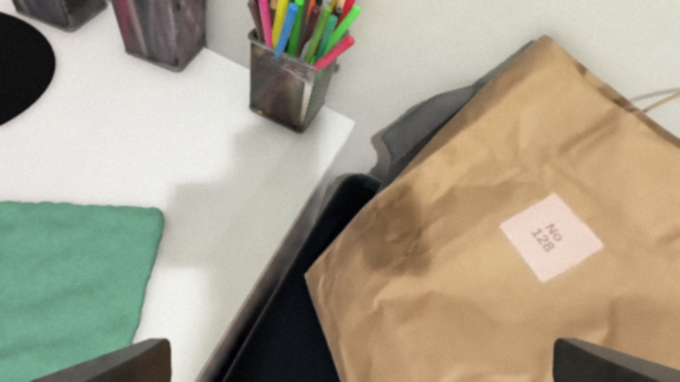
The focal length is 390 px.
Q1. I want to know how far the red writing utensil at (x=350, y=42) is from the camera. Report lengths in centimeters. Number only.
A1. 32.4

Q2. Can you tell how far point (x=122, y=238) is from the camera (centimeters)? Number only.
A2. 31.9

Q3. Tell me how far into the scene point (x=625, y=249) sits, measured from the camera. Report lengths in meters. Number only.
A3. 0.265

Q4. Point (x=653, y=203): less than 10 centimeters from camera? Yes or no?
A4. no

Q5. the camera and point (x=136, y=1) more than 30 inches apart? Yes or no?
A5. no

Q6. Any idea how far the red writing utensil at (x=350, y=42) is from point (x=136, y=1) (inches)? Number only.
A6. 8.9

